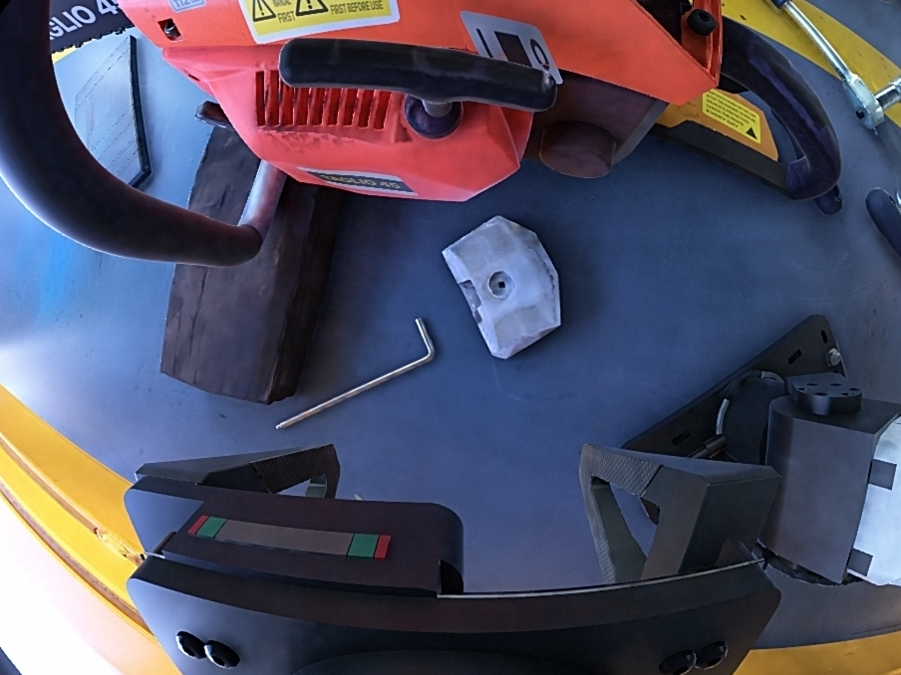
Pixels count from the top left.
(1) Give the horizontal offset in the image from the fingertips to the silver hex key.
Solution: Left by 80 mm
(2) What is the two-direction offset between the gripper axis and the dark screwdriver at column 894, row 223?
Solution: Right by 362 mm / up by 141 mm
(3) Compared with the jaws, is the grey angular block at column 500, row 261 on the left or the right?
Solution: Right
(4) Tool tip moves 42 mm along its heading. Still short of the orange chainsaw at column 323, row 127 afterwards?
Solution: Nope
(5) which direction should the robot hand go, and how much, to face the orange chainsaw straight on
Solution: Left by 53 mm / up by 127 mm
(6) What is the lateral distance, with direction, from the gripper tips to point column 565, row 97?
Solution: Right by 46 mm
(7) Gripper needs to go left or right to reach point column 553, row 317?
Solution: Right
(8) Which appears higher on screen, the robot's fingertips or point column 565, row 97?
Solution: Point column 565, row 97
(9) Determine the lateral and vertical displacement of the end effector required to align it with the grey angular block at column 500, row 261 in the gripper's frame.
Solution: Right by 24 mm / up by 69 mm
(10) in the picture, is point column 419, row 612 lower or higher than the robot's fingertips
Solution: Lower
